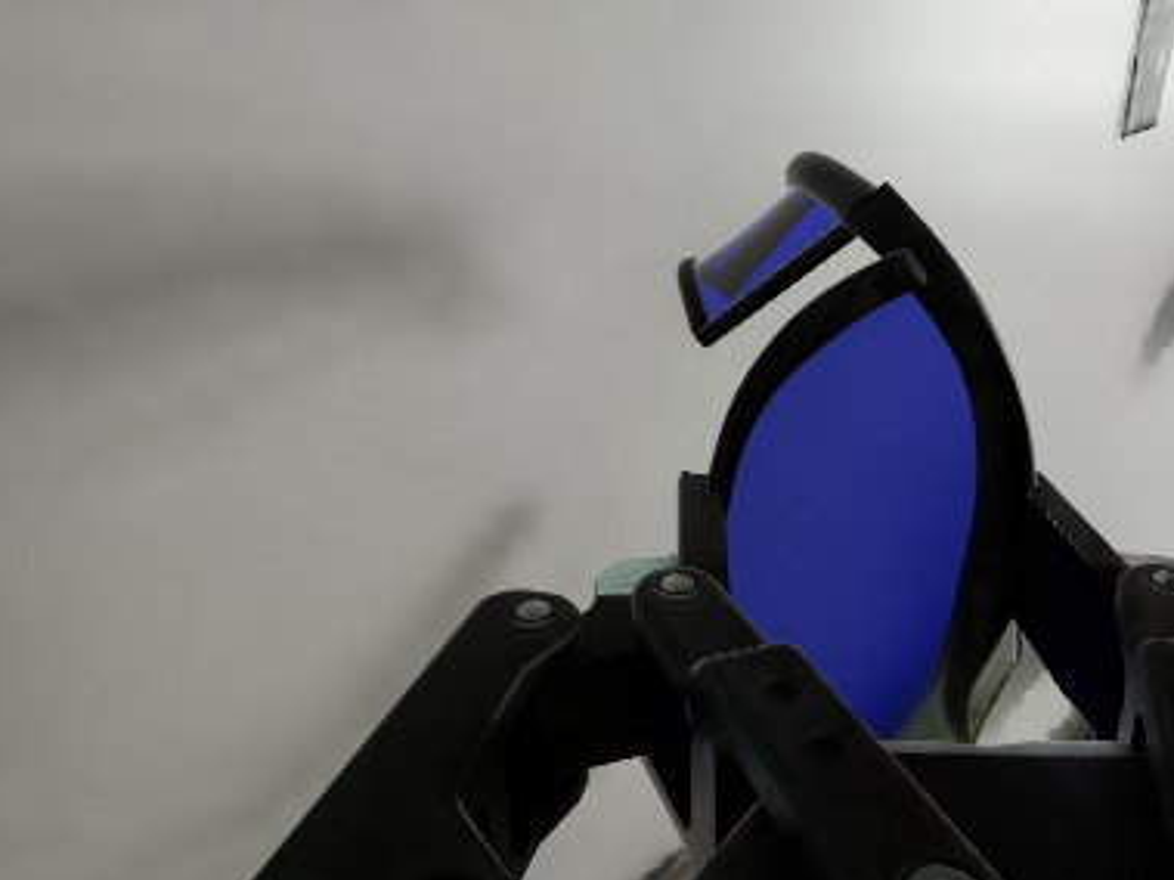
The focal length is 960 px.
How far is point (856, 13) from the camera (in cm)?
23.8
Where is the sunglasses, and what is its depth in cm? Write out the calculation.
Location: (878, 472)
Endpoints: (709, 473), (1031, 425)
Size in the image = √((1031 − 709)² + (473 − 425)²) = 326 px
Actual size ≈ 5.1 cm
Distance = focal length × actual size / size in the image = 960 × 5.1 / 326 = 15.0 cm
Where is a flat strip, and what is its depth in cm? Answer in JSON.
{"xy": [1160, 29], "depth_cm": 35.1}
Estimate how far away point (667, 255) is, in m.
0.220
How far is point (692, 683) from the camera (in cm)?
10.3
